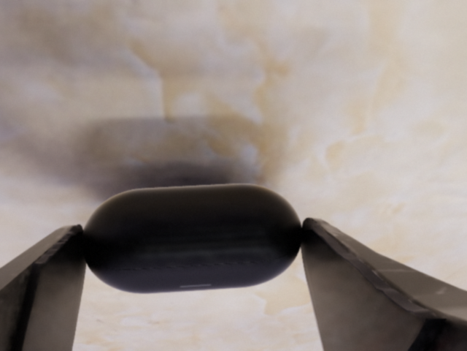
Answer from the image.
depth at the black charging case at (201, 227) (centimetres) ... 13
